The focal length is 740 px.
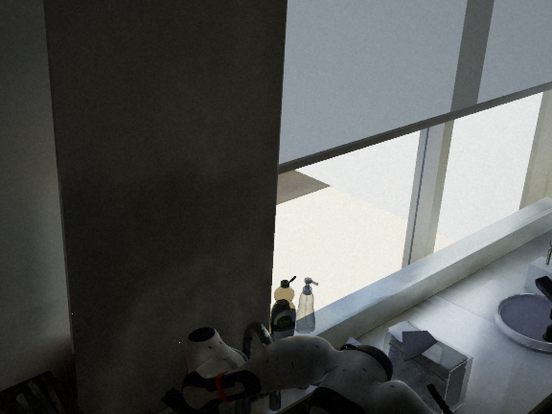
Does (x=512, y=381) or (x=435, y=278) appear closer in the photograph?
(x=512, y=381)

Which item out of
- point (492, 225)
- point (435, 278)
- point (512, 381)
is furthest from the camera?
point (492, 225)

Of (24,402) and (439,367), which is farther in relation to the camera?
(439,367)

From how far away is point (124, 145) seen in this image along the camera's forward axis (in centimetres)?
163.1

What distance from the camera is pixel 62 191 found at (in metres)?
1.563

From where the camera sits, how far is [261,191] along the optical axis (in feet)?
6.539

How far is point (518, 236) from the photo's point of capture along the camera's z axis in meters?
3.194

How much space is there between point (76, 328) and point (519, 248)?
84.65 inches

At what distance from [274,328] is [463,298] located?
90.2 cm

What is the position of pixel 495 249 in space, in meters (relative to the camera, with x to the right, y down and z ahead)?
(0.914, 0.177, 3.080)

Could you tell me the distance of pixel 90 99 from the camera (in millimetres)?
1534

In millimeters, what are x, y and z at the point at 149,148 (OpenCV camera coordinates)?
(-289, -134, 1681)

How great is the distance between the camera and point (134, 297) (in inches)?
71.10

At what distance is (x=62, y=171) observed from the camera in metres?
1.546

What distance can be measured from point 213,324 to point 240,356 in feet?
0.841

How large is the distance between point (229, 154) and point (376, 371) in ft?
2.182

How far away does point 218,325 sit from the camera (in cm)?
206.0
